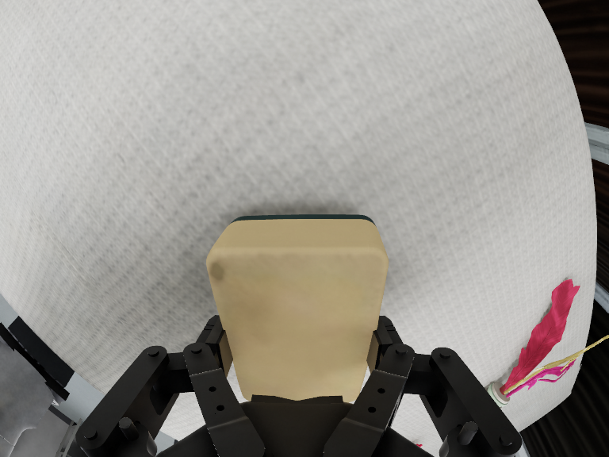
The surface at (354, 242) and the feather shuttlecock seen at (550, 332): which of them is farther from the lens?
feather shuttlecock seen at (550, 332)
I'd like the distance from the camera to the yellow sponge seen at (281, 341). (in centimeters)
12.3
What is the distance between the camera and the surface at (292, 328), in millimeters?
119
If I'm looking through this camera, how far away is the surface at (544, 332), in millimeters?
208
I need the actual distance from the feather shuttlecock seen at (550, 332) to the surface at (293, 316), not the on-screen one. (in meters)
0.295
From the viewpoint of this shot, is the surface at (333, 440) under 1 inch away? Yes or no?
no
